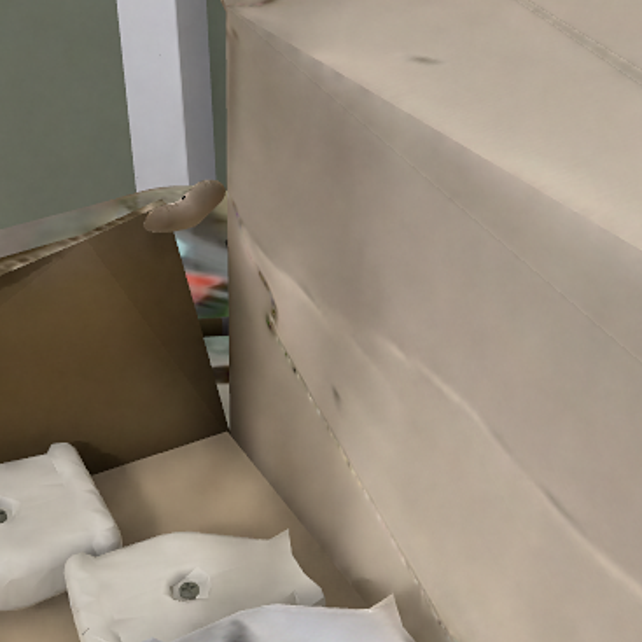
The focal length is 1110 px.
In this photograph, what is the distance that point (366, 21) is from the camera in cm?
20.0

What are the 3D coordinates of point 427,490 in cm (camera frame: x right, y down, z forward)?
(1.9, 3.0, 19.5)

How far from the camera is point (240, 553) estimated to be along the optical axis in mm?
221

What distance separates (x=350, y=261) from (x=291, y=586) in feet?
0.214

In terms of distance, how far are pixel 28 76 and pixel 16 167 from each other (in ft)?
0.236

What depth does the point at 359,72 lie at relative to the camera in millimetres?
186

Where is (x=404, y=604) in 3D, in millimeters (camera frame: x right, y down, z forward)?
(16, 55, 216)

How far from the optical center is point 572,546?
0.532 ft

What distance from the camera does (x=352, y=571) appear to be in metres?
0.234

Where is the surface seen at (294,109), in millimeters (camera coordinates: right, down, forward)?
(-5, -37, 201)

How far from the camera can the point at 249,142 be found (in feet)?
0.726

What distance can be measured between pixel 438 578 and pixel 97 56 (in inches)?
19.79

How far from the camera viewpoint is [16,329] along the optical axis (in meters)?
0.236

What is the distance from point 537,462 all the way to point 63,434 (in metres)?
0.127

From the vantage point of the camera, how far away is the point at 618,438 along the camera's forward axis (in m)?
0.148

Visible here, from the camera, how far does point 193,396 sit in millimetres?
266

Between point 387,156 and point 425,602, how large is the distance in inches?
3.31
